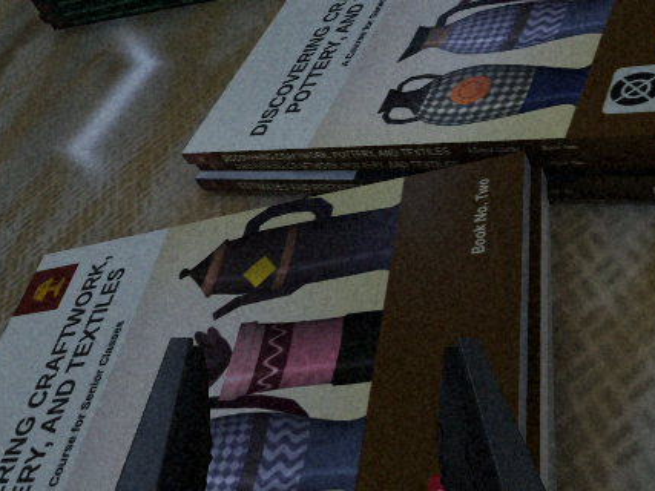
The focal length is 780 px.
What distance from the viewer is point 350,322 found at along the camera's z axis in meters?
0.30

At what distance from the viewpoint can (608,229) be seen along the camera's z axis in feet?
1.04

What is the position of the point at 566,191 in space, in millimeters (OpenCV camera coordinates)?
(100, -23, 330)

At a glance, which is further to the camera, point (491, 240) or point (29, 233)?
point (29, 233)

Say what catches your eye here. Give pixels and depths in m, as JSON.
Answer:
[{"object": "green schoolbook", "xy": [51, 16], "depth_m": 0.740}]

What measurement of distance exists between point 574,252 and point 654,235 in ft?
0.10

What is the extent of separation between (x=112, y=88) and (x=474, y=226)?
15.89 inches

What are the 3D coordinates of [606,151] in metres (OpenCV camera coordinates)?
(0.109, -0.037, 0.309)

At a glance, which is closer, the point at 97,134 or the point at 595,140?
the point at 595,140

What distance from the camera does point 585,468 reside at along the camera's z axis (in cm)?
26.0

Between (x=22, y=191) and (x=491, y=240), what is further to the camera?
(x=22, y=191)

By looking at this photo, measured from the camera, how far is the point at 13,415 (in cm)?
35.7

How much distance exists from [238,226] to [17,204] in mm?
262

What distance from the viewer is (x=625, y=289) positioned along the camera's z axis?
0.30m

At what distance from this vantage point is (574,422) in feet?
0.89

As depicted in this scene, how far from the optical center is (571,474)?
0.26m

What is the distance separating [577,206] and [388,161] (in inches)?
3.49

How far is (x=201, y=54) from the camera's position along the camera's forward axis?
585 millimetres
